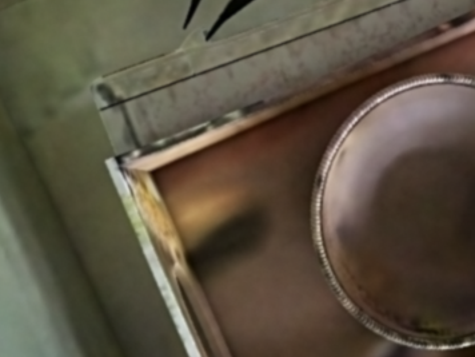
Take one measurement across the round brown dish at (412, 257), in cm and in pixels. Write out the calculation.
Physical span ≈ 25.2 cm
Opposite edges: (440, 73), (440, 348)
Span in pixels = 348 - 73 = 275 px
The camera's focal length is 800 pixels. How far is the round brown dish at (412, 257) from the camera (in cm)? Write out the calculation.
Distance = focal length × physical span / span in pixels = 800 × 25.2 / 275 = 73.3 cm
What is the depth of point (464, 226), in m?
0.786
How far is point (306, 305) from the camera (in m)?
0.769
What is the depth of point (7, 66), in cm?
100.6
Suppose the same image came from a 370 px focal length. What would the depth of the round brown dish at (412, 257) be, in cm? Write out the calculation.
Distance = focal length × physical span / span in pixels = 370 × 25.2 / 275 = 33.9 cm
